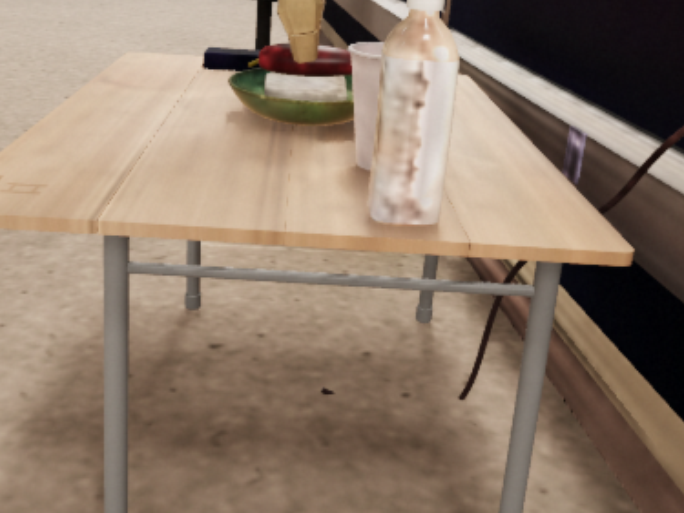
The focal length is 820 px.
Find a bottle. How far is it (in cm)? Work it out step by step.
Position in the image: (411, 185)
Opposite edges: (404, 226), (424, 11)
Apparent span = sqrt((424 - 404)^2 + (226 - 11)^2) = 216 px
Physical span ≈ 18.4 cm
Distance from the camera = focal length * physical span / apparent span = 820 * 18.4 / 216 = 69.9 cm
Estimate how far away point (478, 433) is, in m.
1.204
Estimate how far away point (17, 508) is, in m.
0.995
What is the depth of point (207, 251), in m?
1.769
